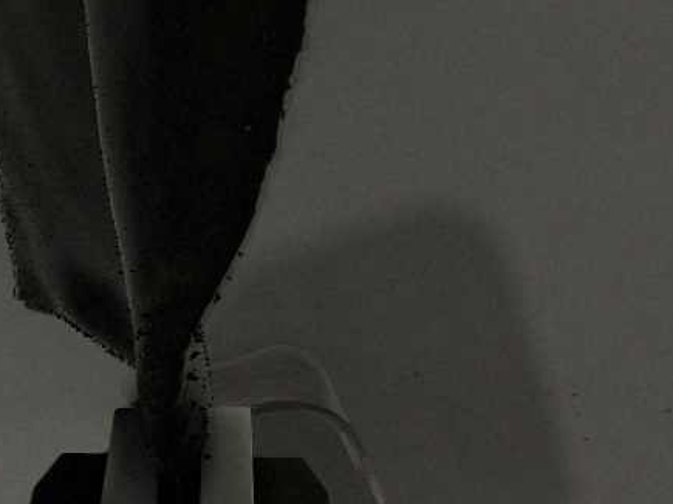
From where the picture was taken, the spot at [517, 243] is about 14.1 inches away.
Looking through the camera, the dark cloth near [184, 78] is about 2.9 inches away.
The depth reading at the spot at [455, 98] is 12.8 inches.
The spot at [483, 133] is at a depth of 13.1 inches.
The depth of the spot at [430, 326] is 14.7 inches.
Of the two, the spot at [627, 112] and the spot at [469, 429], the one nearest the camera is the spot at [627, 112].
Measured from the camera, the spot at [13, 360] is 14.3 inches away.
